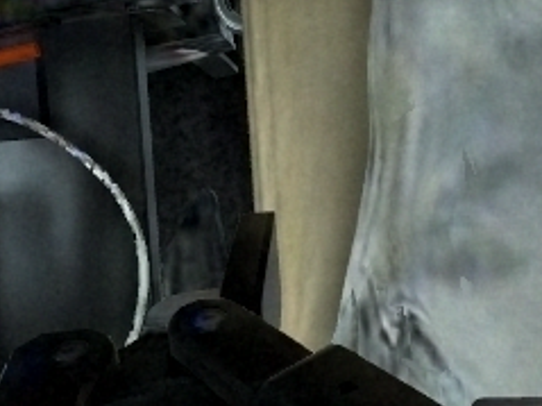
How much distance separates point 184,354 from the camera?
0.107 metres

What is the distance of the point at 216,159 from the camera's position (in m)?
1.096

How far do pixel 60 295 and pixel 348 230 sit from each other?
172mm

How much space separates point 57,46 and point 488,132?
233mm

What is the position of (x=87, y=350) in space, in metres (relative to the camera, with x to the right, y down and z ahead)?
(-0.025, 0.020, 0.108)

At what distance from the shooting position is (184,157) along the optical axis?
1.100 m

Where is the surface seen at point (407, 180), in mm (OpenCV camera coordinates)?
(33, -6, 187)

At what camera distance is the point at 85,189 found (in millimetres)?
344

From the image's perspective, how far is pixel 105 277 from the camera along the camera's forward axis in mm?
345

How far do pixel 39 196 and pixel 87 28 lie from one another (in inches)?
2.99

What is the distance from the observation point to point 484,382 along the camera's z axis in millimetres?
181

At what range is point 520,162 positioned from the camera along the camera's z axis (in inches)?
6.16

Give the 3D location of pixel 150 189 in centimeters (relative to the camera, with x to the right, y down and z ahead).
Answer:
(-5.3, -0.6, 35.1)

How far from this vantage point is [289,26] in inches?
8.67

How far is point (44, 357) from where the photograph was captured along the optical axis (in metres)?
0.107
